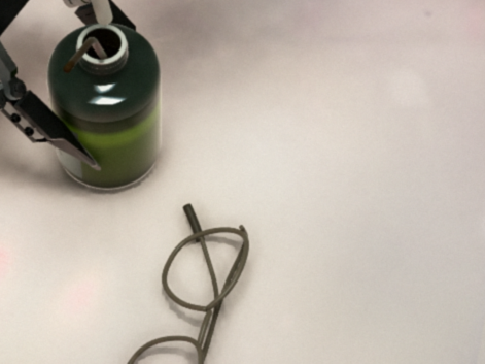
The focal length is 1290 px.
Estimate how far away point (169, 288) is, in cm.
67.5
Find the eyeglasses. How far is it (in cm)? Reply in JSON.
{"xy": [244, 235], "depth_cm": 67.8}
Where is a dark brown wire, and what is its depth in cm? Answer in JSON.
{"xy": [76, 58], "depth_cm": 53.8}
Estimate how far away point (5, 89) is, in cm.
64.8
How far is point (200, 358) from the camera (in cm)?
63.6
